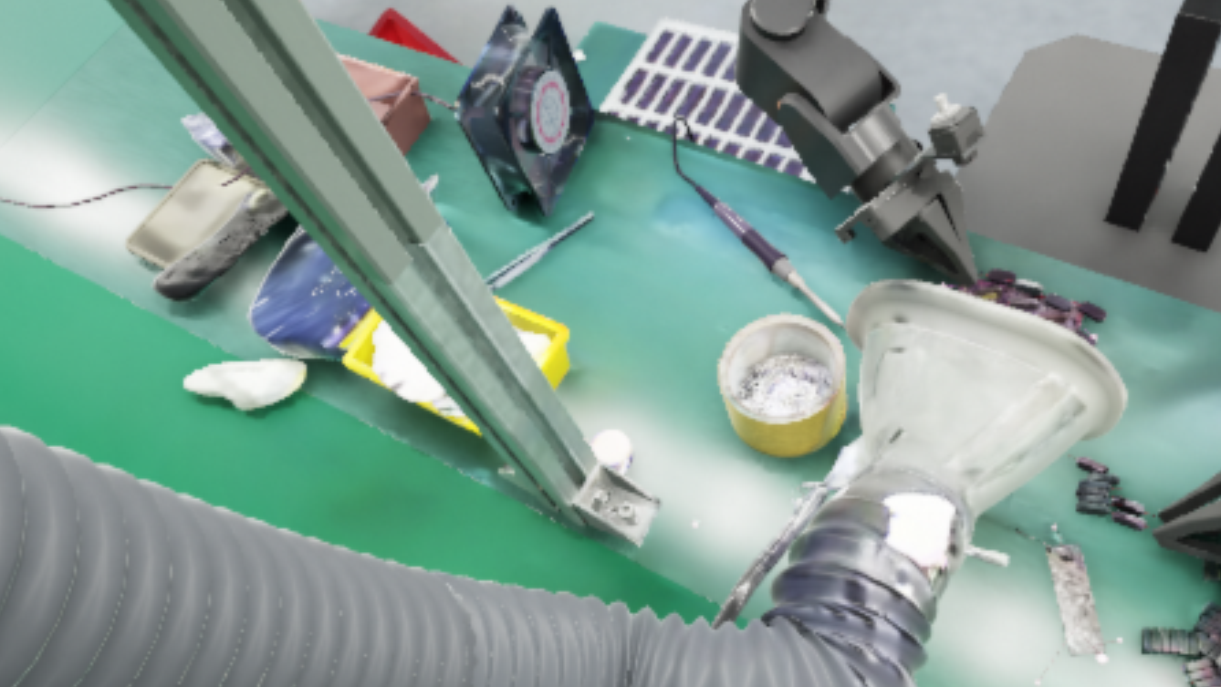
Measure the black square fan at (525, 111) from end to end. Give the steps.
Real size ~ 14.2 cm
Opposite edges: (490, 183), (565, 33)
Size in the image = sqrt((565 - 490)**2 + (183 - 33)**2) = 168 px
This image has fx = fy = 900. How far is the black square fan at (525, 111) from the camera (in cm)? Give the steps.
Distance from the camera = focal length * real size / size in the image = 900 * 14.2 / 168 = 76.1 cm
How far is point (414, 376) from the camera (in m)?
0.678
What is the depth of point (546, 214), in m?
0.800
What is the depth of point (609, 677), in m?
0.411
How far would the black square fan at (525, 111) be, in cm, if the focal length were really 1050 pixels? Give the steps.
Distance from the camera = focal length * real size / size in the image = 1050 * 14.2 / 168 = 88.8 cm
